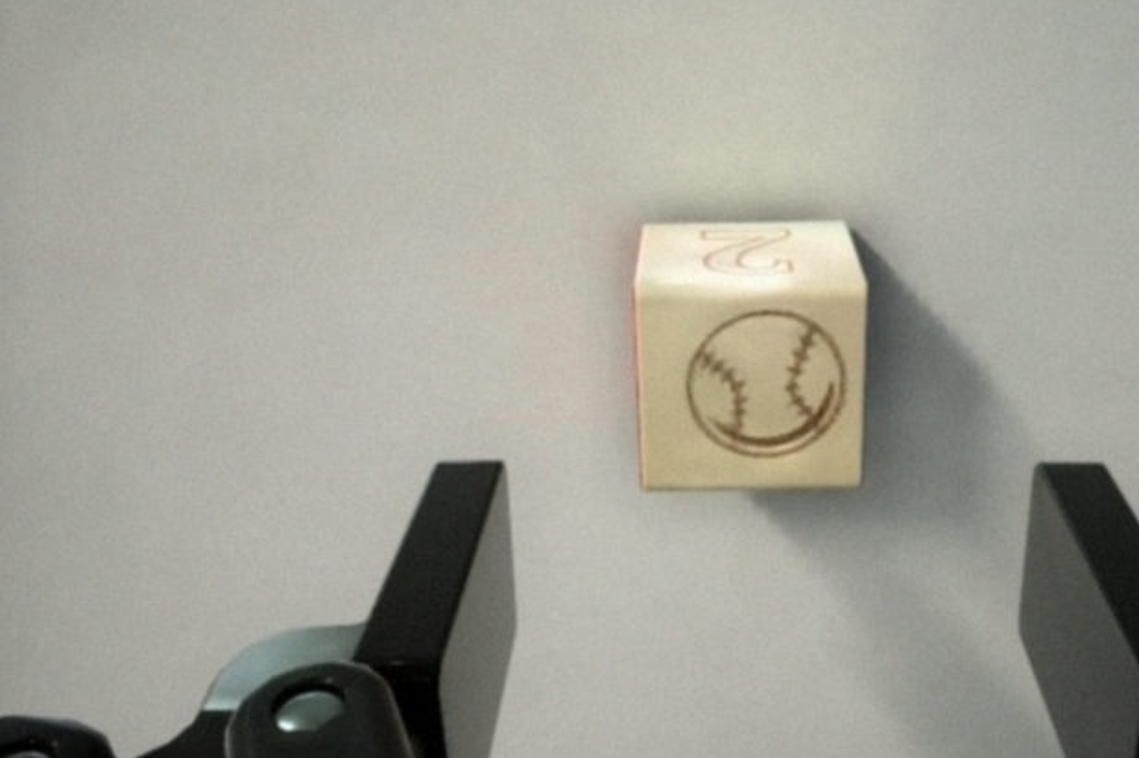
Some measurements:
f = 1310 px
- The letter block width, in millimeters?
- approximately 30 mm
- Please tell me the depth of the letter block as seen from the camera. (in millimeters)
- approximately 169 mm
